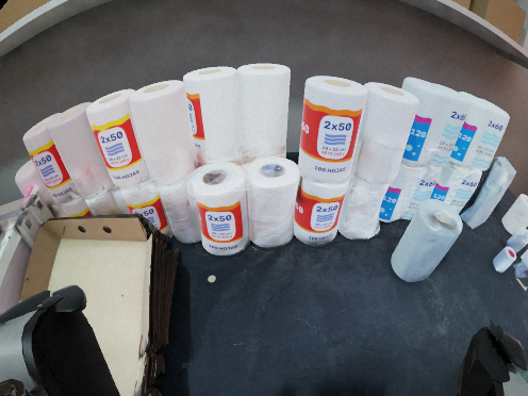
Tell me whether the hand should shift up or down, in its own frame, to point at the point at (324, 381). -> down
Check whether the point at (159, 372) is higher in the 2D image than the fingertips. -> no
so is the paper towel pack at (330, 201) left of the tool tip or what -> no
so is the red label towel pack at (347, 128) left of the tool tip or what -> no
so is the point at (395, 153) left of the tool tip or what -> no
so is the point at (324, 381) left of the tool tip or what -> no
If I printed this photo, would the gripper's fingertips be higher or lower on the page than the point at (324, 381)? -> higher
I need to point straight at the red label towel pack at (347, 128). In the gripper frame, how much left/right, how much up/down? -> right 10.2 cm; up 13.5 cm
